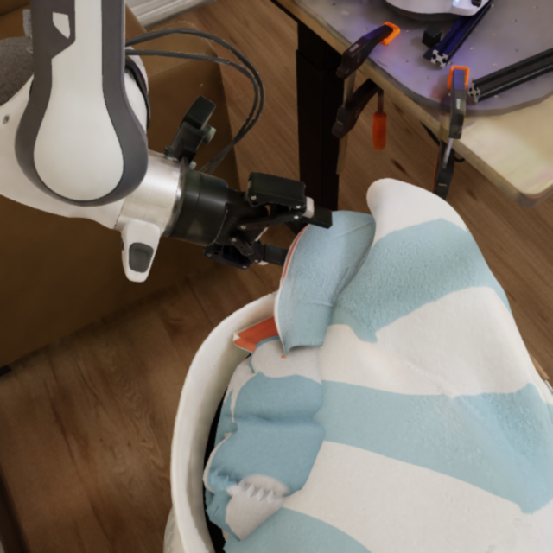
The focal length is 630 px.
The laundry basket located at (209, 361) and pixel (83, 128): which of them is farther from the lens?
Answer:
laundry basket located at (209, 361)
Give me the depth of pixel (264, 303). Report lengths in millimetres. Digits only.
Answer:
719
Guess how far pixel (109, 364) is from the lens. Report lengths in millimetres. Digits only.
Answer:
1515
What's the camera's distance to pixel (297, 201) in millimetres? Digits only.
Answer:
631
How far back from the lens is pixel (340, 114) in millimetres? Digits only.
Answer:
899
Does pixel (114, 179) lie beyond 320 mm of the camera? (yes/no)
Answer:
Yes
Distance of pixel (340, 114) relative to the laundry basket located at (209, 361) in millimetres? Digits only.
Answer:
417
